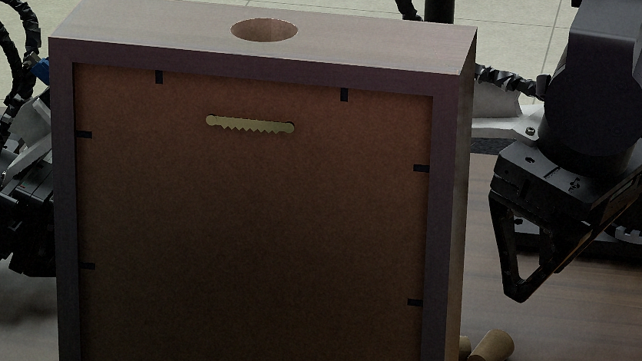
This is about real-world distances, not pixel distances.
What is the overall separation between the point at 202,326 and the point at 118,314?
4.9cm

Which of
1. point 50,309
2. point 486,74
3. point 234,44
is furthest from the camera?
point 50,309

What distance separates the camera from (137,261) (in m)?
1.159

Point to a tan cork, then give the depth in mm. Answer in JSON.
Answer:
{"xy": [491, 351], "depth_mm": 1334}

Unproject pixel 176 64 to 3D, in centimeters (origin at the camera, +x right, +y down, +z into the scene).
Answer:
(-7.6, -6.1, 110.2)

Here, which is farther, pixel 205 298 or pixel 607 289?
pixel 607 289

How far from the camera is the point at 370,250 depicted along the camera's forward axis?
1128mm

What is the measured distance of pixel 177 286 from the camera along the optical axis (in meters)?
1.161

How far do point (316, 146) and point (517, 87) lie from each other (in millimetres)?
190

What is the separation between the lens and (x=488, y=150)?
2288mm

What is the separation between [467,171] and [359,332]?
108mm

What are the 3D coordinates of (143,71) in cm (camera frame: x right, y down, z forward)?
(-9.4, -5.8, 111.1)

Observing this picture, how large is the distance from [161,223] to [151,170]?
0.031 metres

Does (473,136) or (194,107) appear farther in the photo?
(473,136)

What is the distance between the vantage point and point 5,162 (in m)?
1.379

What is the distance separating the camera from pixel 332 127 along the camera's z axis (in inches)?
43.42

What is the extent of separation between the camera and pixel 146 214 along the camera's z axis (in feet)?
3.760

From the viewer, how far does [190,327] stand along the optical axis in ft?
3.839
